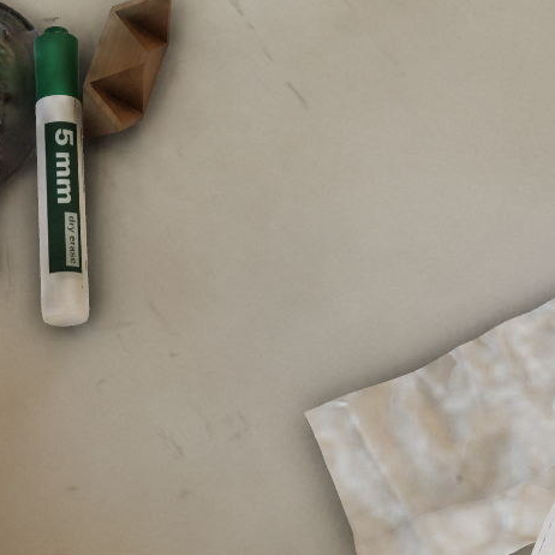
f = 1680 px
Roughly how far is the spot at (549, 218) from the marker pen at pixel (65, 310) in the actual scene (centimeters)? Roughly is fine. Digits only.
19

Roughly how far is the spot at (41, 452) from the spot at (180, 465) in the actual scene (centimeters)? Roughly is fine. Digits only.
5

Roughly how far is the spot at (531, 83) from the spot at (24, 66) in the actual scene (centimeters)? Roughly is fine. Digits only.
20

